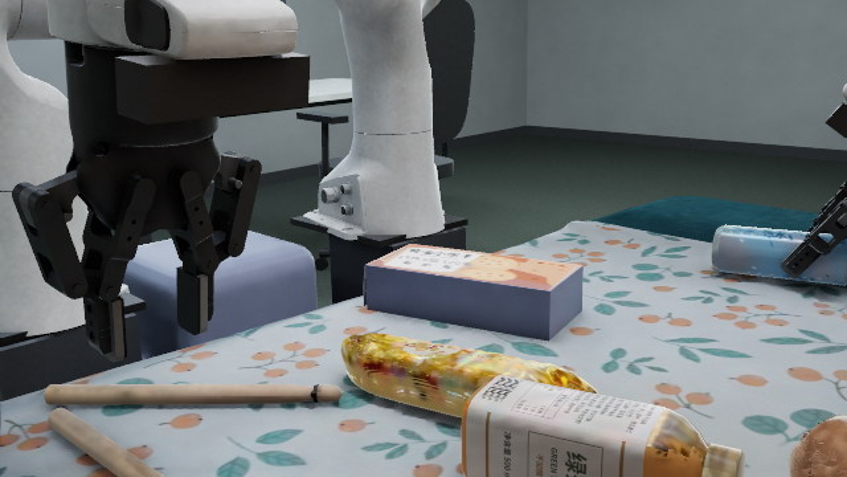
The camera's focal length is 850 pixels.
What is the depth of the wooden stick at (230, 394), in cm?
67.3
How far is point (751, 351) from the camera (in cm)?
74.5
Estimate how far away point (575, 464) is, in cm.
49.6
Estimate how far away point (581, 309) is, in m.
0.853
